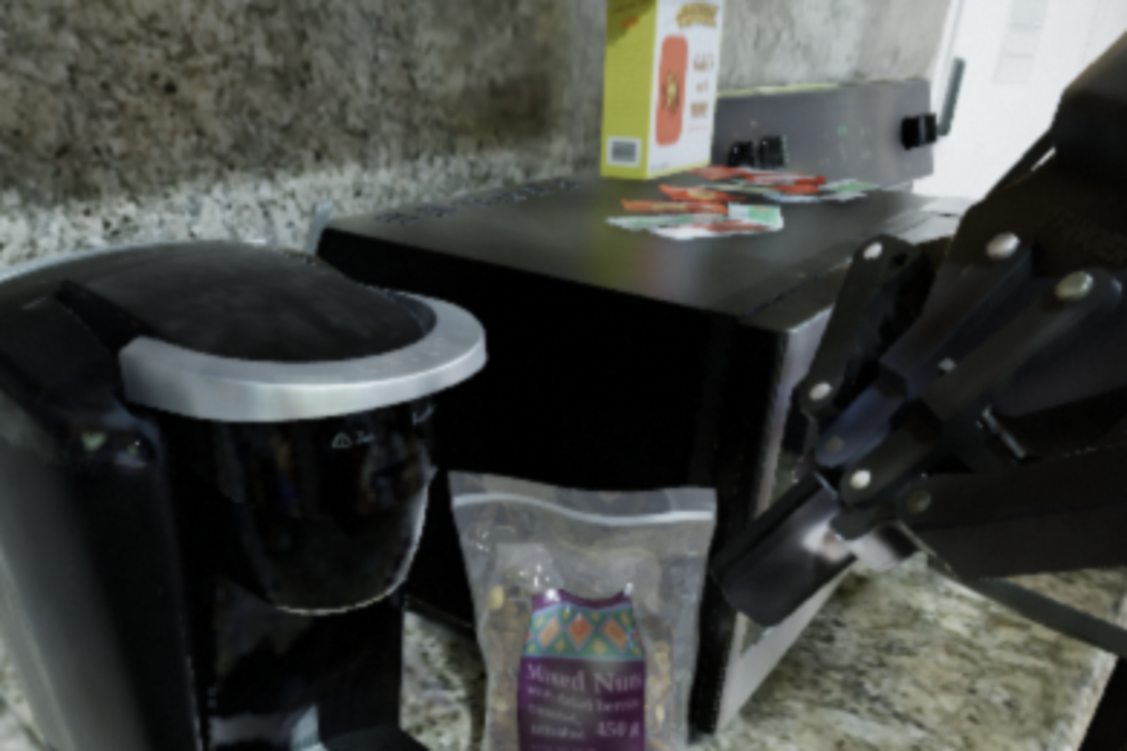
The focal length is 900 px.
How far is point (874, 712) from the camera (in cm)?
62.8
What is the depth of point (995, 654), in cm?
68.9
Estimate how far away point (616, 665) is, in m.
0.511
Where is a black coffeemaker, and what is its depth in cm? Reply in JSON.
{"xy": [189, 616], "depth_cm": 41.1}
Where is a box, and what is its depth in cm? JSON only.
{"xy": [648, 70], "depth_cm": 75.8}
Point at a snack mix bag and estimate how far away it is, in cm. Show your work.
Location: (602, 700)
Edge pixels: (477, 632), (698, 647)
Span in pixels = sqrt((698 - 477)^2 + (647 - 632)^2) = 222 px
True span ≈ 13.2 cm
Depth = focal length * true span / span in pixels = 900 * 13.2 / 222 = 53.5 cm
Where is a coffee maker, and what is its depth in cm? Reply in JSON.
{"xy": [18, 639], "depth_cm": 48.0}
